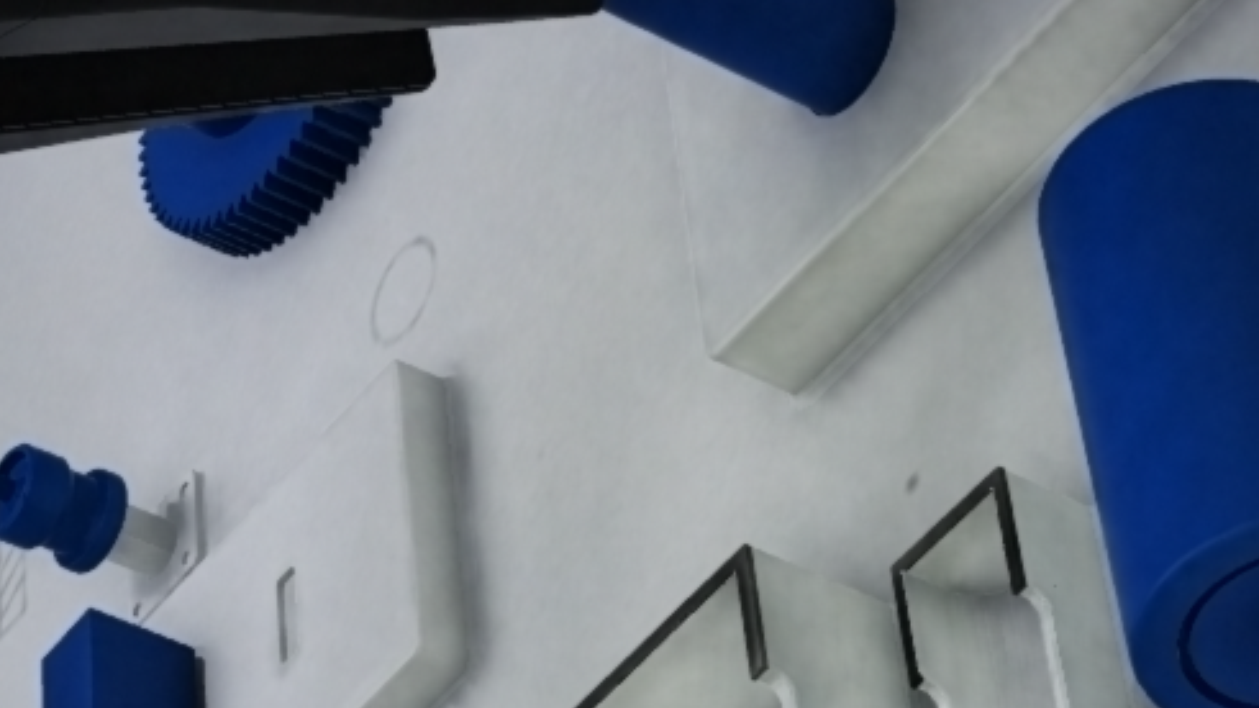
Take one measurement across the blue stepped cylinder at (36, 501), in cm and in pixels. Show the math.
Physical span ≈ 1.3 cm
Opposite edges: (21, 548), (53, 454)
Span in the image = √((53 - 21)² + (548 - 454)²) = 99 px
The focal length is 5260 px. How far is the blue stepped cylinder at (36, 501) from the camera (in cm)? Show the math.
Distance = focal length · physical span / span in the image = 5260 · 1.3 / 99 = 69.1 cm
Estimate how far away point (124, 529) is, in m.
0.720
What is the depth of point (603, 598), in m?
0.626
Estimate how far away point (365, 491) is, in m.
0.667
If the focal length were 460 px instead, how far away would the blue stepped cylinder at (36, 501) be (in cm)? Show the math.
Distance = focal length · physical span / span in the image = 460 · 1.3 / 99 = 6.0 cm
